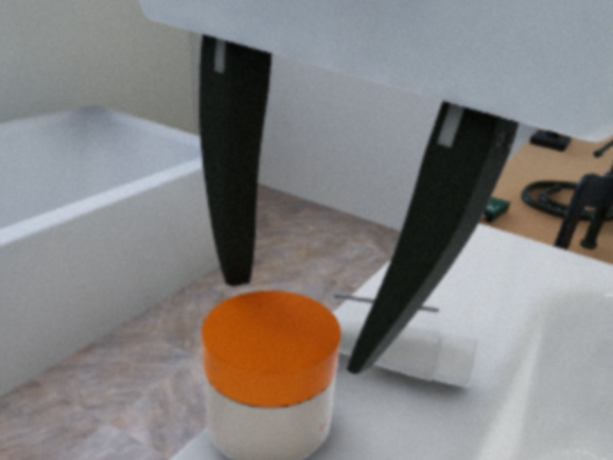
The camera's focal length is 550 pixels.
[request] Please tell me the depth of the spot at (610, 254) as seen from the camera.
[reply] 58.2 cm
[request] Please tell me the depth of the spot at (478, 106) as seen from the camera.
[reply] 16.0 cm
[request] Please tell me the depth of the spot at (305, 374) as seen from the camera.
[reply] 21.2 cm
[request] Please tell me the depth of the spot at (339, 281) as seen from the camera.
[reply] 198.8 cm
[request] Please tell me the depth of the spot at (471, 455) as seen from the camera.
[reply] 24.9 cm
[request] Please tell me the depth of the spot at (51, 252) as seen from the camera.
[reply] 142.8 cm
